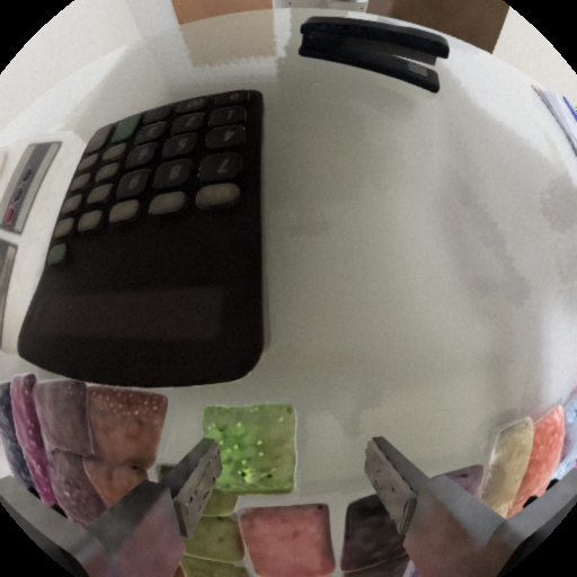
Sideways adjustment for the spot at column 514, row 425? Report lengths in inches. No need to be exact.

The side-to-side move that centers the gripper on the spot at column 514, row 425 is 5 in right.

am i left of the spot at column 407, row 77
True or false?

true

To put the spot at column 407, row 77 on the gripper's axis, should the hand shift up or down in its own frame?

In the end effector's frame, the vertical direction toward the spot at column 407, row 77 is up.

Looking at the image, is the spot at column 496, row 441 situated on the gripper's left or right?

Horizontally, the spot at column 496, row 441 is offset from the gripper to the right.

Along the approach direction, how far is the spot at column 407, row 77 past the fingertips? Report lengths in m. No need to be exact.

The approach depth from the fingertips to the spot at column 407, row 77 is about 0.01 m.

